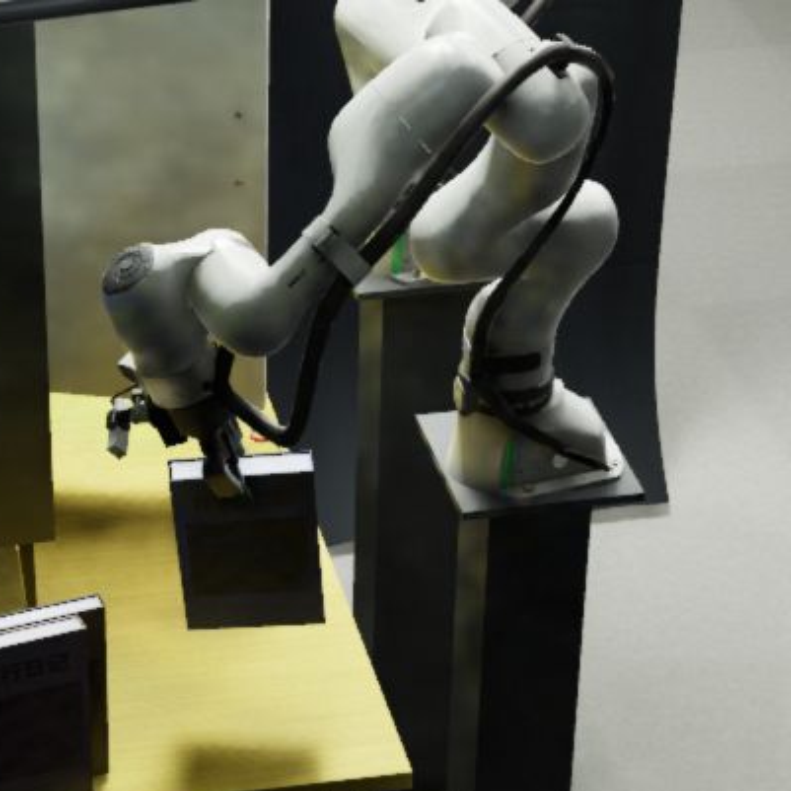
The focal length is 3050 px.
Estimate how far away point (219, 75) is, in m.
3.842
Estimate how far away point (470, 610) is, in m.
4.006
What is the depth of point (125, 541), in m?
4.069
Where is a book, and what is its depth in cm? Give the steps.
Pixel: (225, 576)
Edges: (177, 547), (319, 536)
Size in the image = √((319 − 177)² + (547 − 536)²) = 142 px
Real size ≈ 16.7 cm
Distance = focal length × real size / size in the image = 3050 × 16.7 / 142 = 358.7 cm
